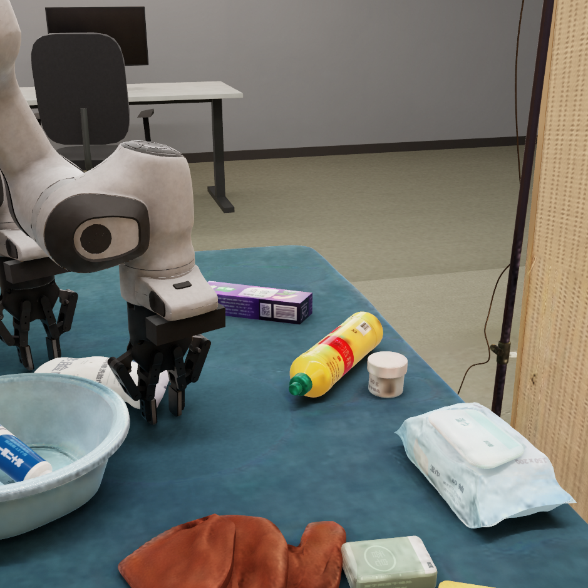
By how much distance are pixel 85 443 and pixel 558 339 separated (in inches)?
56.02

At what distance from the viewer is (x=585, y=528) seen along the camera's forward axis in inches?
31.66

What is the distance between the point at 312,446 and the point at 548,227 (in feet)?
4.24

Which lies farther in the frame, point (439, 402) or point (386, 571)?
point (439, 402)

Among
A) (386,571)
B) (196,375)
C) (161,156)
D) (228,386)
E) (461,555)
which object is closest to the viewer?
(386,571)

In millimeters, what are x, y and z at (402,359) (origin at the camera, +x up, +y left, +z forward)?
(-89, -146, 1074)

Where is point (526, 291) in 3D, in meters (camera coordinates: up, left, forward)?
(0.006, -0.631, 2.175)

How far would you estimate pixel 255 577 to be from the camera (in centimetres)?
69.6

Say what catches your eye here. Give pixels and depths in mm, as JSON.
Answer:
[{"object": "small green soap box", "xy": [411, 572], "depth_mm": 706}, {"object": "light blue wet wipes pack", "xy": [463, 451], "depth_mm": 819}, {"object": "lamp stand", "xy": [534, 116], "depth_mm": 1747}, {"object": "purple box", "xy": [250, 305], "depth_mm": 1332}, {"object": "brown cloth", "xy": [202, 559], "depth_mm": 709}]

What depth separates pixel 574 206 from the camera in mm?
1905

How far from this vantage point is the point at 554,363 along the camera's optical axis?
6.700 feet

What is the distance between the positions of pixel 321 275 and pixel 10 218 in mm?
656

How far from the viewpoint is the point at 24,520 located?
0.78 meters

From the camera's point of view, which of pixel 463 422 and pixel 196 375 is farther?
pixel 196 375

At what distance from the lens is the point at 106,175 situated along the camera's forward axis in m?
0.84

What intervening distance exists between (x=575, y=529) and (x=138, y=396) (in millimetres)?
518

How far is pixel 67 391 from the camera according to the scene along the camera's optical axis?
3.095ft

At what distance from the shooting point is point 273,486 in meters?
0.87
